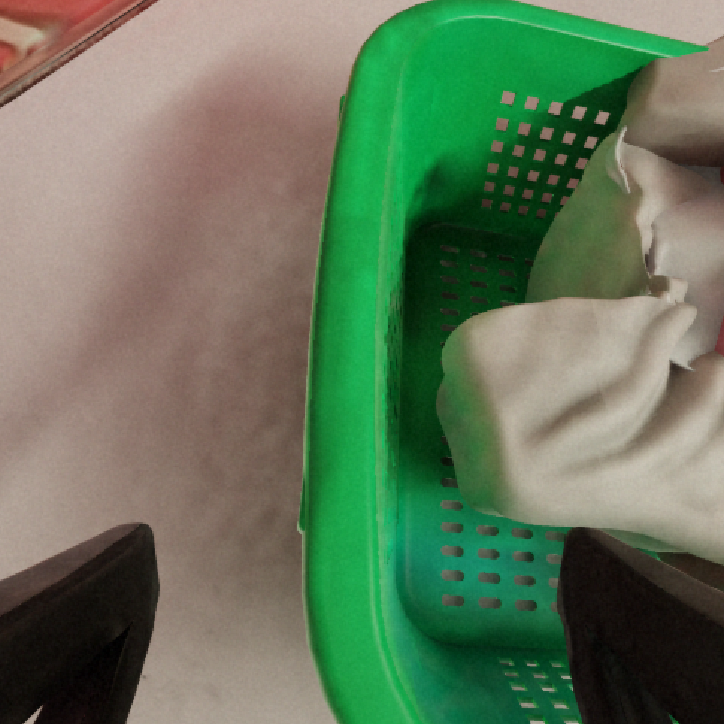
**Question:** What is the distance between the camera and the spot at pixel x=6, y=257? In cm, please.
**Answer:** around 24.2 centimeters

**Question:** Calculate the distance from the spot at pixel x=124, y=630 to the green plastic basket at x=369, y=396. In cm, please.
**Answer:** around 7.8 centimeters

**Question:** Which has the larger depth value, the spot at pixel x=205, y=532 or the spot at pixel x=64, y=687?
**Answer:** the spot at pixel x=205, y=532

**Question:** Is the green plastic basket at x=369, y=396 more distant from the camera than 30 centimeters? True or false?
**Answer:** false

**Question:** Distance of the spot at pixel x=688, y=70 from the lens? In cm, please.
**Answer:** around 21.4 centimeters

